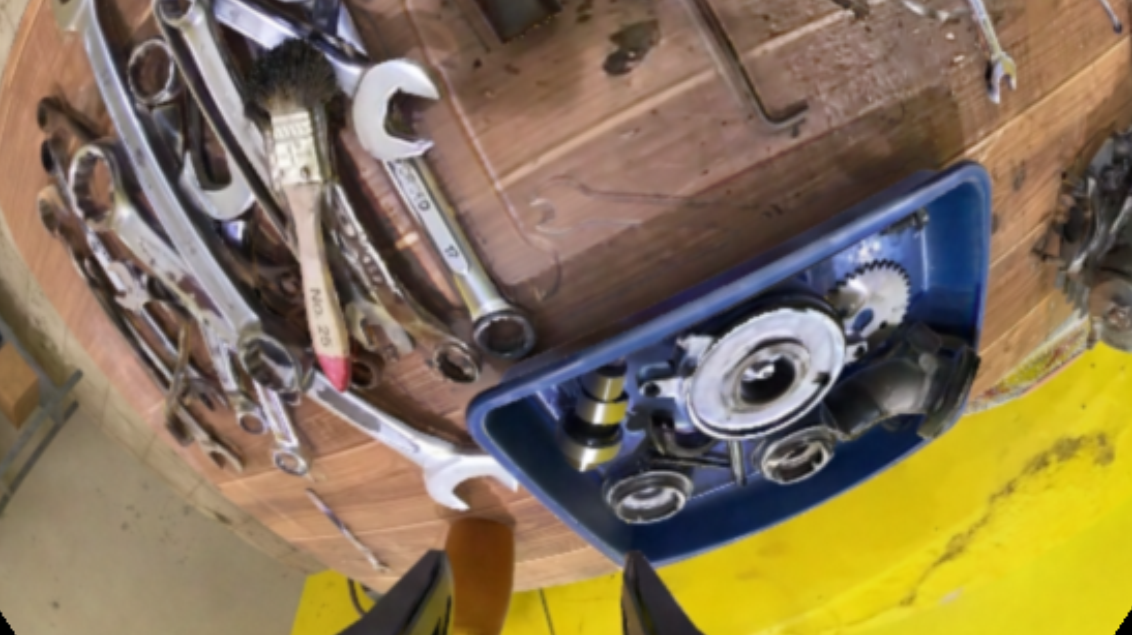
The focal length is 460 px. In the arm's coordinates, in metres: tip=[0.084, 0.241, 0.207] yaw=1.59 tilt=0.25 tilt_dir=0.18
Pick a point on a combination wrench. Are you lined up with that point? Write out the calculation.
Combination wrench: pixel (491, 305)
Spot straight below the gripper: (539, 298)
Gap right in the image: about -0.021 m
Gap up in the image: about 0.001 m
Image right, in the arm's axes = (cos(yaw), sin(yaw)) = (cos(1.59), sin(1.59)) = (-0.019, 1.000)
Image up, in the arm's axes = (-sin(yaw), cos(yaw)) = (-1.000, -0.019)
Move = gap right * image right + gap up * image up = -0.021 * (-0.019, 1.000) + 0.001 * (-1.000, -0.019) = (-0.001, -0.021) m
Target = tip + move = (0.084, 0.241) + (-0.001, -0.021) = (0.083, 0.220) m
Length of the move = sqrt((-0.001)^2 + (-0.021)^2) = 0.021 m
Lined up (within 0.02 m)? 0.021 >= 0.02, so no
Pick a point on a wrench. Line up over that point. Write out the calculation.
Wrench: pixel (369, 133)
Spot straight below the gripper: (539, 298)
Gap right in the image: about -0.058 m
Gap up in the image: about 0.084 m
Image right, in the arm's axes = (cos(yaw), sin(yaw)) = (cos(1.59), sin(1.59)) = (-0.019, 1.000)
Image up, in the arm's axes = (-sin(yaw), cos(yaw)) = (-1.000, -0.019)
Move = gap right * image right + gap up * image up = -0.058 * (-0.019, 1.000) + 0.084 * (-1.000, -0.019) = (-0.083, -0.060) m
Target = tip + move = (0.084, 0.241) + (-0.083, -0.060) = (0.001, 0.181) m
Length of the move = sqrt((-0.083)^2 + (-0.060)^2) = 0.102 m
Lined up to begin with (within 0.02 m)? 0.102 >= 0.02, so no
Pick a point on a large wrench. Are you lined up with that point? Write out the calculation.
Large wrench: pixel (150, 240)
Spot straight below the gripper: (539, 298)
Gap right in the image: about -0.192 m
Gap up in the image: about 0.047 m
Image right, in the arm's axes = (cos(yaw), sin(yaw)) = (cos(1.59), sin(1.59)) = (-0.019, 1.000)
Image up, in the arm's axes = (-sin(yaw), cos(yaw)) = (-1.000, -0.019)
Move = gap right * image right + gap up * image up = -0.192 * (-0.019, 1.000) + 0.047 * (-1.000, -0.019) = (-0.043, -0.193) m
Target = tip + move = (0.084, 0.241) + (-0.043, -0.193) = (0.041, 0.048) m
Length of the move = sqrt((-0.043)^2 + (-0.193)^2) = 0.198 m
Lined up (within 0.02 m)? 0.198 >= 0.02, so no
